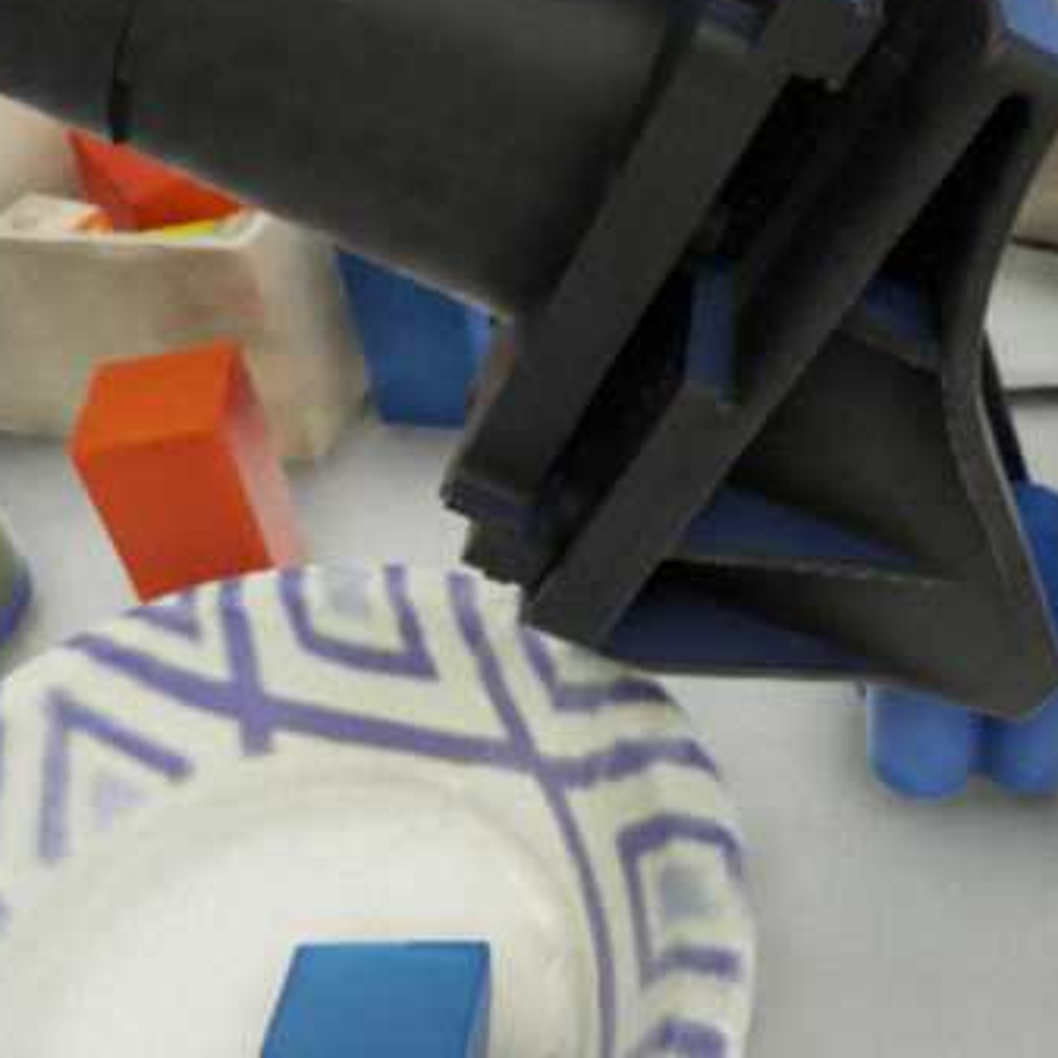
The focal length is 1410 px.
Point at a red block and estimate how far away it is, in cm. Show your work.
Position in the image: (196, 469)
Endpoints: (91, 502), (272, 440)
Size in the image = sqrt((272 - 91)^2 + (502 - 440)^2) = 191 px
True size: about 3.9 cm
Distance = focal length * true size / size in the image = 1410 * 3.9 / 191 = 28.8 cm
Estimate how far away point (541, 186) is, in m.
0.17
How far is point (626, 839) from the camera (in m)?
0.22
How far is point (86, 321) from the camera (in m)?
0.34
